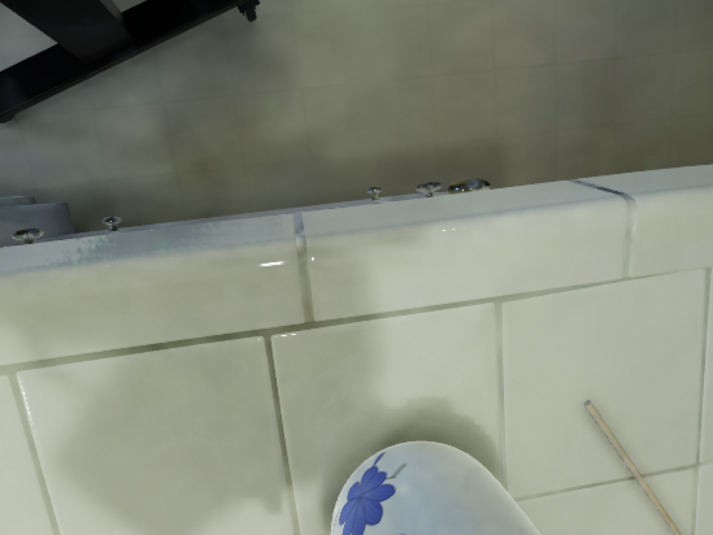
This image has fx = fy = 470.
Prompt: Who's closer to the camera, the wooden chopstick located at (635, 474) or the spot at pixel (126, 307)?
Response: the spot at pixel (126, 307)

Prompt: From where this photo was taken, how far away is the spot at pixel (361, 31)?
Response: 108.1 centimeters

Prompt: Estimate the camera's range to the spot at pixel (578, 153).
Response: 121.7 centimeters

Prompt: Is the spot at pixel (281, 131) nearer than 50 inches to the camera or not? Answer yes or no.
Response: yes

